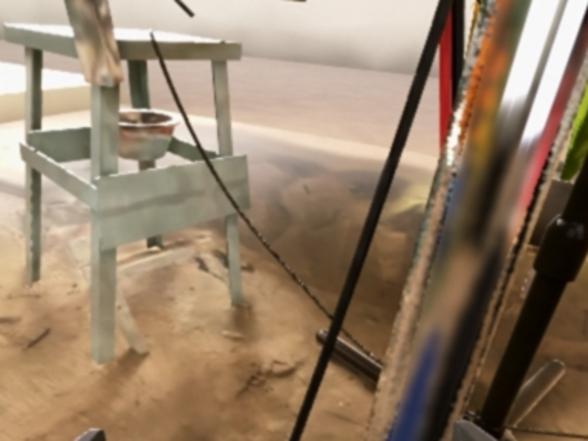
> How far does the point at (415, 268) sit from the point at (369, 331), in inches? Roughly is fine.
35 inches.
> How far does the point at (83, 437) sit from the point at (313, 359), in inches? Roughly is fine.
34 inches.
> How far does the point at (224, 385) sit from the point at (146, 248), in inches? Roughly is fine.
23 inches.
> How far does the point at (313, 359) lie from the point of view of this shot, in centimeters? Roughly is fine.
92 centimeters.
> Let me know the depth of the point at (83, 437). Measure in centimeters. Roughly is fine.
9 centimeters.
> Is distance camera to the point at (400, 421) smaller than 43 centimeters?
Yes.
